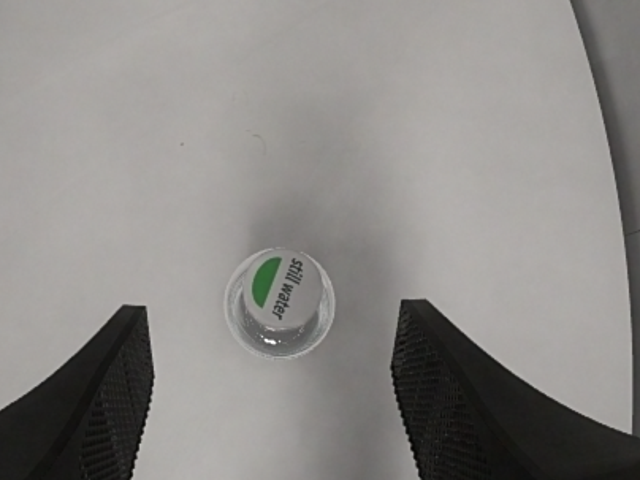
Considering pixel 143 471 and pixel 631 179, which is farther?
pixel 631 179

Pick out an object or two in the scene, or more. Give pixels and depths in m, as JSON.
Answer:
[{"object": "white bottle cap", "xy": [281, 287], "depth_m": 0.191}]

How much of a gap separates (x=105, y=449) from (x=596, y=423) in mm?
84

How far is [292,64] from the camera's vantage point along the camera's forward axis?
410 mm

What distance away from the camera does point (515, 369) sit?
37.6 cm

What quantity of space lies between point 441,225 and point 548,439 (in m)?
0.336

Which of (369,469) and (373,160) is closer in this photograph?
(369,469)

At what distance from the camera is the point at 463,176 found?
1.324 feet

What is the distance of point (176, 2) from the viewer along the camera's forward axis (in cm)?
41.4

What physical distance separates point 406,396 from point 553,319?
32.4cm

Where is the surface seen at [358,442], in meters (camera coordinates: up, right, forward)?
(-0.148, 0.030, 0.354)

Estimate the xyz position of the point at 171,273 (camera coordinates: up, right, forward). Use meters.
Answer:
(-0.024, -0.109, 0.366)

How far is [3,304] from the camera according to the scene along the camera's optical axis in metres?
0.348

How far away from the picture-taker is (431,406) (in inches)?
3.88

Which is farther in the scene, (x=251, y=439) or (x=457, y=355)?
(x=251, y=439)

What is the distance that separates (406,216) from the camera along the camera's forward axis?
0.392m

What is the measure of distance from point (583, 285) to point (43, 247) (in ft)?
1.456

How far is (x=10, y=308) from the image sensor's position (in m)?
0.348
